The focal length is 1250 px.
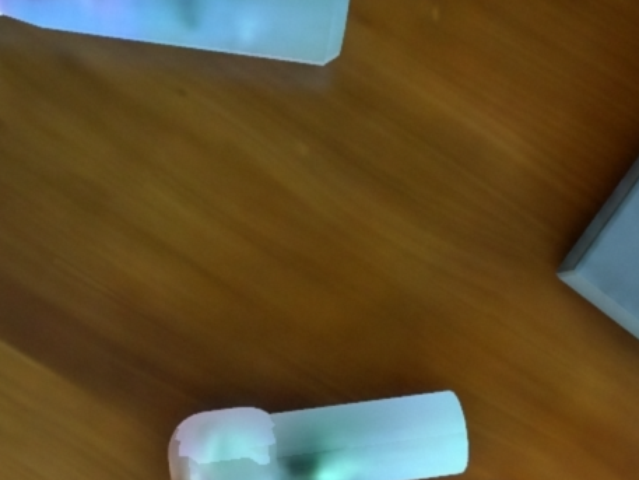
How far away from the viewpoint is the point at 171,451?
0.418m

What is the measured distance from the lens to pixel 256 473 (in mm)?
413

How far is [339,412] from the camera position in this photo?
1.408ft

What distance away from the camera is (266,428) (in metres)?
0.418

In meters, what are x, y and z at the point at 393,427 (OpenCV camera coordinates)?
(0.025, 0.063, 0.425)

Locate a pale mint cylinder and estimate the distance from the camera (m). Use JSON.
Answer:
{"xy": [238, 479], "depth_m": 0.412}

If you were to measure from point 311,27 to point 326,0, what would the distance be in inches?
0.42

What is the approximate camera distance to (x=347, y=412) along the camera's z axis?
429mm

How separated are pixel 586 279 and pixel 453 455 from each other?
0.078 meters

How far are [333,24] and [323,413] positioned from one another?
132 millimetres

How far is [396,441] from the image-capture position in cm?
42.4

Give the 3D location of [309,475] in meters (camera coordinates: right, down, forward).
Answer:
(-0.003, 0.079, 0.421)

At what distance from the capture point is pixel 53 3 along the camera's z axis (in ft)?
1.379

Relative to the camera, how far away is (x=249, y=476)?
1.353 feet

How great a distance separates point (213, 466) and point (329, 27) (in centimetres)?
15.1
